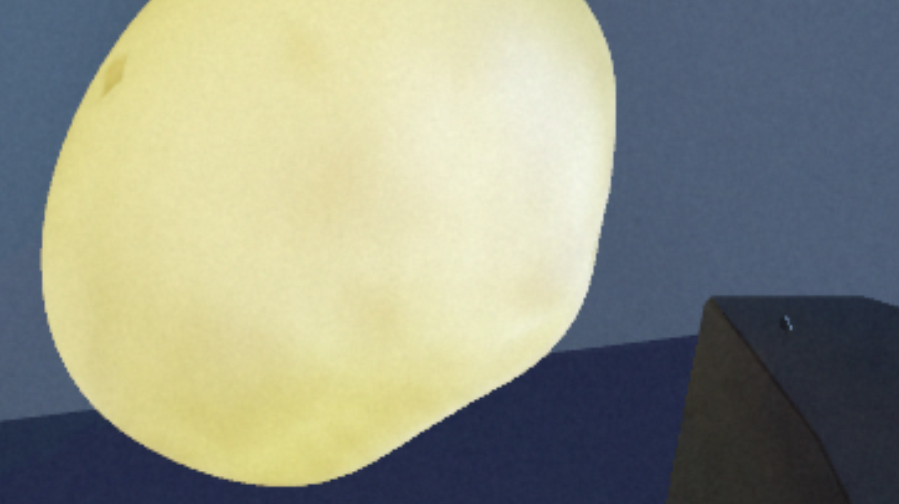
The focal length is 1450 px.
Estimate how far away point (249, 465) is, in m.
0.098
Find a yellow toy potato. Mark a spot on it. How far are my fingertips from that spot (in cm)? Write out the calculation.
Where the fingertips would meet: pixel (278, 413), depth ≈ 8.4 cm
Yellow toy potato: pixel (227, 227), depth ≈ 8.8 cm
Forward = object depth - fingertip depth = 8.8 - 8.4 = 0.4 cm
Right of the fingertips ≈ -0.3 cm
Down from the fingertips ≈ -1.1 cm
Distance = √(forward² + right² + down²) = √(0.4² + (-0.3)² + (-1.1)²) = 1.2 cm
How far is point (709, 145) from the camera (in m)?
0.122
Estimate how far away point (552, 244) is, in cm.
8.9
